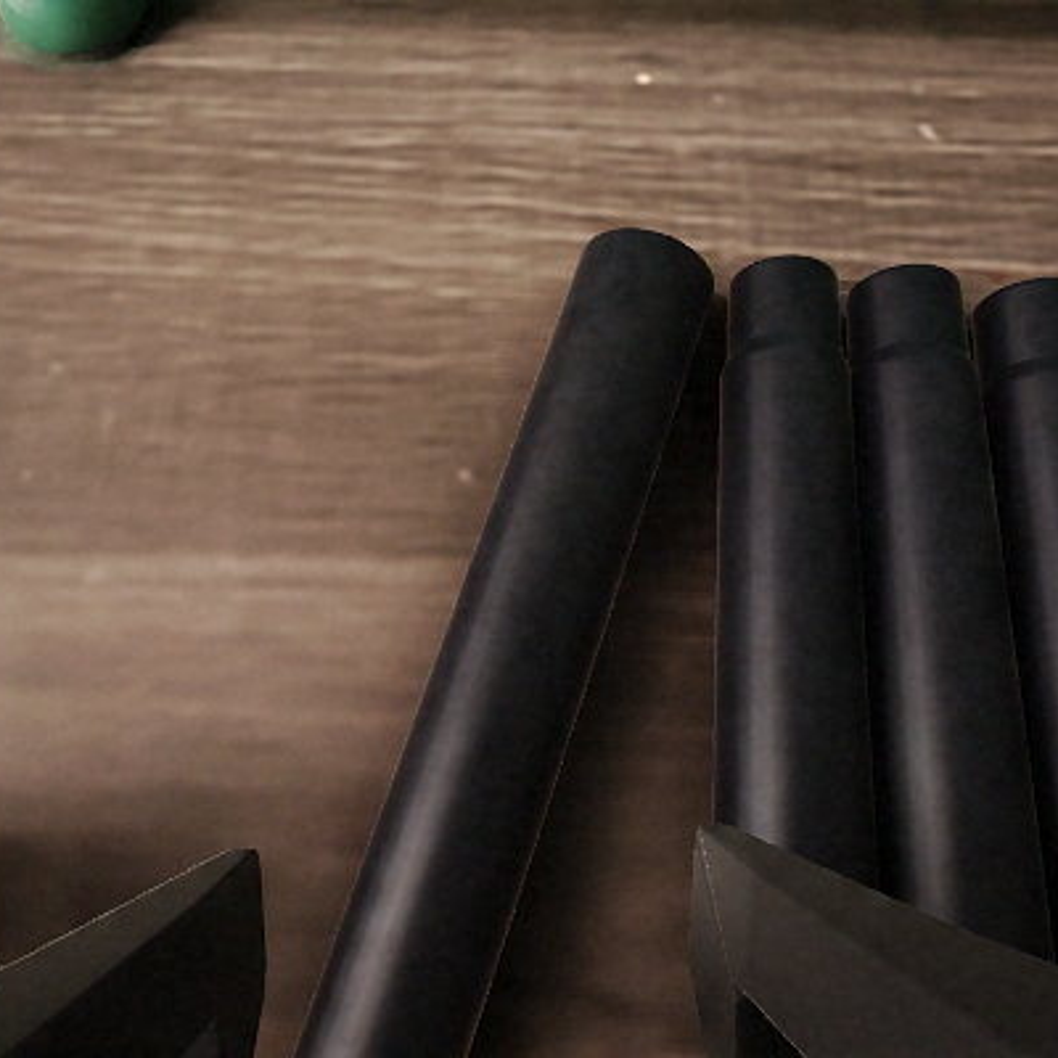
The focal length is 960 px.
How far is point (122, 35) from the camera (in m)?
0.21
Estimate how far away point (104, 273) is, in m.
0.19
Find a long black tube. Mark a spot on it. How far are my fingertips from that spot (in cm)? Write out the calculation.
Where the fingertips would meet: at (475, 904), depth ≈ 8.7 cm
Long black tube: at (453, 778), depth ≈ 13.1 cm
Ahead = object depth - fingertip depth = 13.1 - 8.7 = 4.4 cm
Right of the fingertips ≈ -0.3 cm
Down from the fingertips ≈ 0.0 cm
Total distance = √(ahead² + right² + down²) = √(4.4² + (-0.3)² + 0.0²) = 4.4 cm
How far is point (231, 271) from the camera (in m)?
0.19
